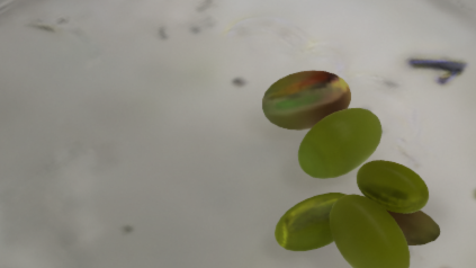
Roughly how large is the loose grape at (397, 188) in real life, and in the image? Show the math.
Real size ≈ 2.5 cm
Opposite edges: (358, 169), (426, 203)
Size in pixels = sqrt((426 - 358)^2 + (203 - 169)^2) = 76 px
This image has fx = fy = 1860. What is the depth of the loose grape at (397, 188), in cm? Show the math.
Distance from the camera = focal length * real size / size in pixels = 1860 * 2.5 / 76 = 61.2 cm
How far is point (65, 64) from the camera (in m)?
0.680
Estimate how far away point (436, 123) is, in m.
0.648
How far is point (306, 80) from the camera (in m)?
0.640
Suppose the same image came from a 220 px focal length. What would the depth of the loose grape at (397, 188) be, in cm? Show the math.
Distance from the camera = focal length * real size / size in pixels = 220 * 2.5 / 76 = 7.2 cm
